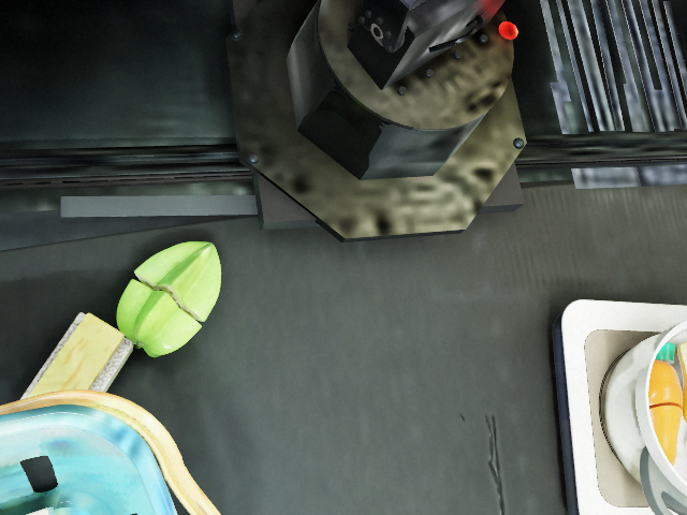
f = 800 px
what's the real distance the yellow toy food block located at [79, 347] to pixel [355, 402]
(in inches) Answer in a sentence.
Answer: In the real scene, the yellow toy food block located at [79, 347] and pixel [355, 402] are separated by 6.9 inches, point to point.
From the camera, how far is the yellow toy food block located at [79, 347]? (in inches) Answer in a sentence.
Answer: The camera is separated from the yellow toy food block located at [79, 347] by 17.7 inches.
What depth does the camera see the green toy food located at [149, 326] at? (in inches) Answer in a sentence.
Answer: In camera coordinates, the green toy food located at [149, 326] has a depth of 17.9 inches.
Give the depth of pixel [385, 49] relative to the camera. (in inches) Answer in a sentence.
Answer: Pixel [385, 49] has a depth from the camera of 17.1 inches.
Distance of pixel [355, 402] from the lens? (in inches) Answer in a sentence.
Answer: Pixel [355, 402] sits 20.3 inches from the camera.
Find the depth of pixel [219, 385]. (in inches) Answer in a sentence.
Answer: From the lens, pixel [219, 385] is about 19.5 inches away.
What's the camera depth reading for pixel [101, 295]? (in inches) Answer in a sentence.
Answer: The distance from the camera to pixel [101, 295] comes out to 19.4 inches.
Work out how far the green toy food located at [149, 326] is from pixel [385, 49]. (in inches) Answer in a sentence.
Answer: Going straight from the green toy food located at [149, 326] to pixel [385, 49] covers 8.0 inches.
